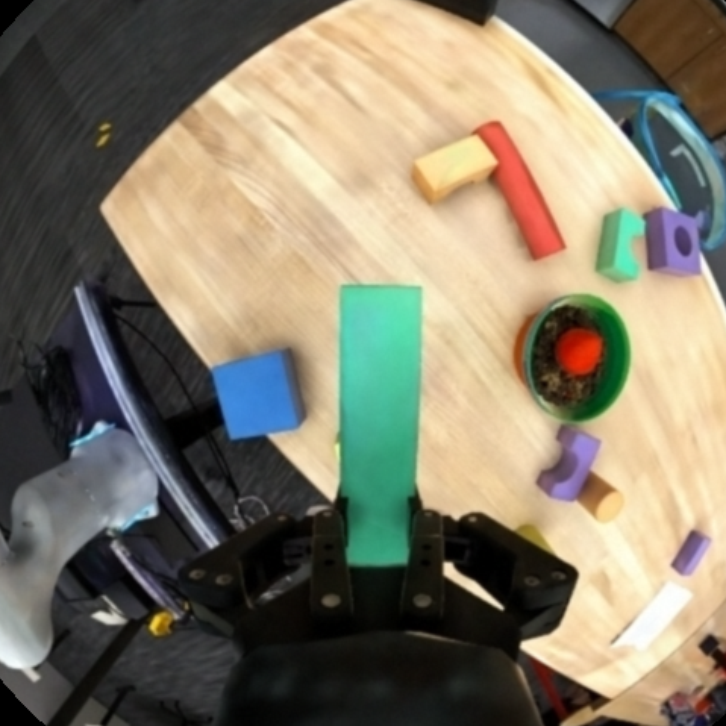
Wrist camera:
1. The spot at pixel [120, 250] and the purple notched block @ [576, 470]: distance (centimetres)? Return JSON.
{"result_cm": 187.8}
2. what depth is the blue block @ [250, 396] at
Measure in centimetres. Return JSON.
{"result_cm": 31.2}
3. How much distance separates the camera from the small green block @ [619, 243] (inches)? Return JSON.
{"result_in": 10.8}
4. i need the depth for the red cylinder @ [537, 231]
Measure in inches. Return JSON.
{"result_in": 11.1}
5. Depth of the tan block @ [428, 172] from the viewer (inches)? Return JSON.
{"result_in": 11.0}
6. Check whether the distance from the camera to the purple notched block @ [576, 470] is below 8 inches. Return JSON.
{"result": false}
